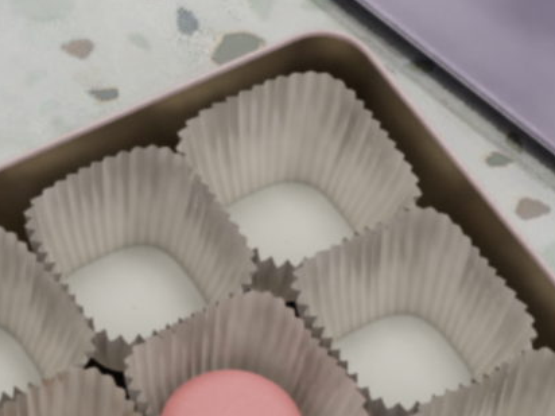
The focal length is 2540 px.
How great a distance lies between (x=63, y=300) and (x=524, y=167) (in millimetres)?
170

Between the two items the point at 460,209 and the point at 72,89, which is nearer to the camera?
the point at 460,209

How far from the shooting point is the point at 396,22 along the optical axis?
821 mm

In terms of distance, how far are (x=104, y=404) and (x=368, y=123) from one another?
0.12 metres

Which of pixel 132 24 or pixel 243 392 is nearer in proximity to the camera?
pixel 243 392

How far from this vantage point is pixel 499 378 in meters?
0.72

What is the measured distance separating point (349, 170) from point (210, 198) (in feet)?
0.19

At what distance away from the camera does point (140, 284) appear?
30.04 inches

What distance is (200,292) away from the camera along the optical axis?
76.3 cm

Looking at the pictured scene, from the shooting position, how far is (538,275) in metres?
0.72

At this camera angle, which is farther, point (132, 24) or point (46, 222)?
point (132, 24)

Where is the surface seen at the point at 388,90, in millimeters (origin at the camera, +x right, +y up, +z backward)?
(33, 35, -757)

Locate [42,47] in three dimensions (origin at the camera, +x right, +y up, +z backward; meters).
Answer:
(-0.075, 0.051, -0.817)

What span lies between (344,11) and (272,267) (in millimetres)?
136

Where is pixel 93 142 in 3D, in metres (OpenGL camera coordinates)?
(-0.053, 0.019, -0.739)

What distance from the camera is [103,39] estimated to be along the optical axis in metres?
0.82

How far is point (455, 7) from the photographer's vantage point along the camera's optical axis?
84.1cm

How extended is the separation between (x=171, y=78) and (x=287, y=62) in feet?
0.20

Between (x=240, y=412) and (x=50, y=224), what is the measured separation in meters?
0.08

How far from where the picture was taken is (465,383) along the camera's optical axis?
754 millimetres

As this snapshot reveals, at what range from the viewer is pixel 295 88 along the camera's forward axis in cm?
77.2
